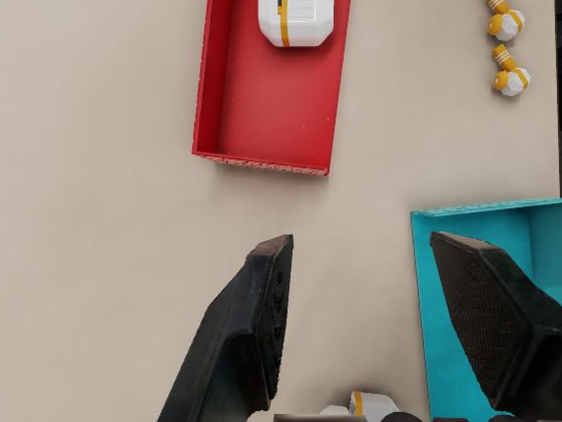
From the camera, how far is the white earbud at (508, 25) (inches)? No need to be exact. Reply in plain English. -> The white earbud at (508, 25) sits 6 in from the camera.
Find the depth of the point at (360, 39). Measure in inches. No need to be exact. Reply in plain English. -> The point at (360, 39) lies at roughly 7 in from the camera.
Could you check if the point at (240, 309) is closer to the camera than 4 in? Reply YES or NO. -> YES.
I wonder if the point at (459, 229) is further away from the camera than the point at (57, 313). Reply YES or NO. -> NO.
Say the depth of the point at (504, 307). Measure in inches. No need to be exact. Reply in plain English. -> The camera sees the point at (504, 307) at a depth of 2 in.
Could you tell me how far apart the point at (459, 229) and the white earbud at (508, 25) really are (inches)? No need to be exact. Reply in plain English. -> The segment joining the point at (459, 229) and the white earbud at (508, 25) has a length of 5 in.
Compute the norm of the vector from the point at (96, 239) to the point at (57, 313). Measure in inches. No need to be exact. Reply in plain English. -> A straight line from the point at (96, 239) to the point at (57, 313) would be 2 in long.
